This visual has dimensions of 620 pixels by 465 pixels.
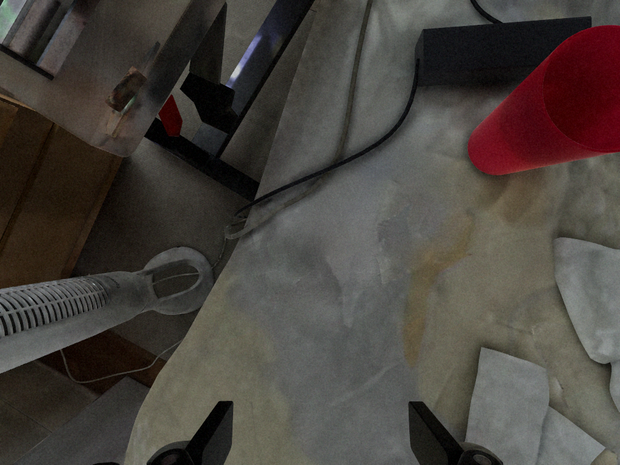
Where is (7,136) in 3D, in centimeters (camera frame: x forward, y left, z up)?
(65.2, 76.2, 24.2)

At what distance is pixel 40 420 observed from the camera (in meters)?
0.828

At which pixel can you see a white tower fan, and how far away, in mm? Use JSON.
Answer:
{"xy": [59, 303], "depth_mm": 490}

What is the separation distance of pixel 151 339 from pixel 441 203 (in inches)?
44.41

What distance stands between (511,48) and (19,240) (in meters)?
1.201

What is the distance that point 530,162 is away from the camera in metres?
0.200

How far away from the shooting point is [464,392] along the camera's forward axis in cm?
27.4

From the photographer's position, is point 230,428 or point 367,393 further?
point 367,393

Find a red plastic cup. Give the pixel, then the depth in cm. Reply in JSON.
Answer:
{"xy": [534, 135], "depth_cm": 17.3}

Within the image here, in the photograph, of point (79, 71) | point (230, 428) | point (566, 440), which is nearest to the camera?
point (230, 428)

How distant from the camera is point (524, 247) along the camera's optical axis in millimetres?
260

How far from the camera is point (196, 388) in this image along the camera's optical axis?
28.4 centimetres

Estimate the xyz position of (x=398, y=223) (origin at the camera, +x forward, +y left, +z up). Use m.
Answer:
(0.285, -0.098, 0.010)

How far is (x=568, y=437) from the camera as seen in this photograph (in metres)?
0.253

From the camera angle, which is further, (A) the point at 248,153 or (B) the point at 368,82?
(A) the point at 248,153

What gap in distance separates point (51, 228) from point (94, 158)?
265mm

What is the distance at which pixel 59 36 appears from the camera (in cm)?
19.7

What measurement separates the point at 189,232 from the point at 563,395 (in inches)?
41.00

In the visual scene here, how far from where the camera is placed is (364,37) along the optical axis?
0.294 metres
